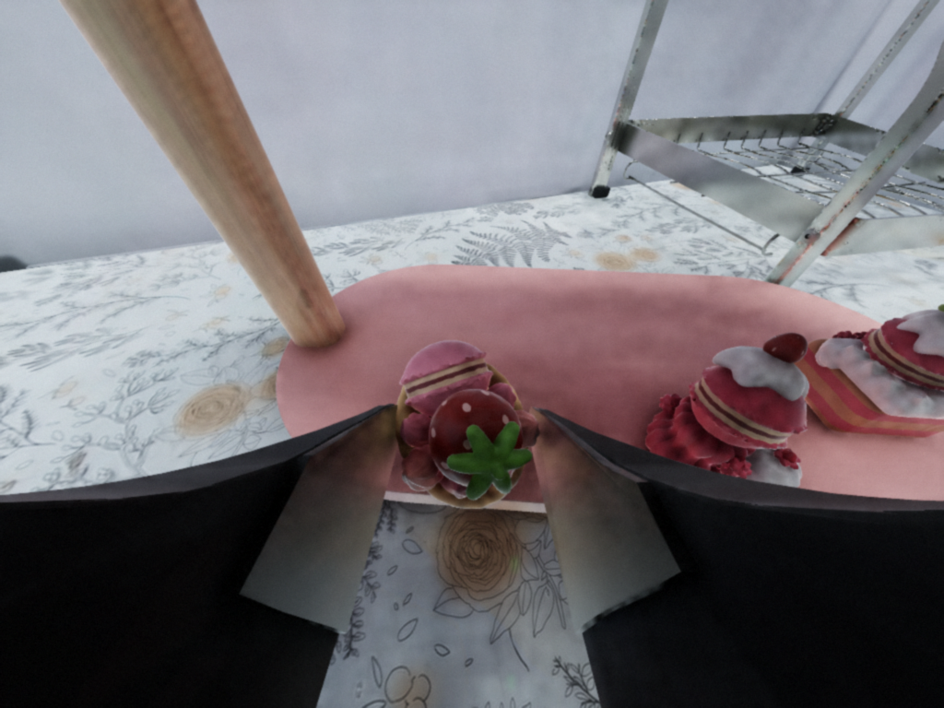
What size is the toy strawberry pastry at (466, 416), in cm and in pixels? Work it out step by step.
Actual size ~ 5.3 cm
Edge pixels: (432, 496), (489, 364)
Size in the image = sqrt((489 - 432)**2 + (496 - 364)**2) = 144 px
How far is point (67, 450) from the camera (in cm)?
16.4
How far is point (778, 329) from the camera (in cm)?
19.0
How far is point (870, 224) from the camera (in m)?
0.199
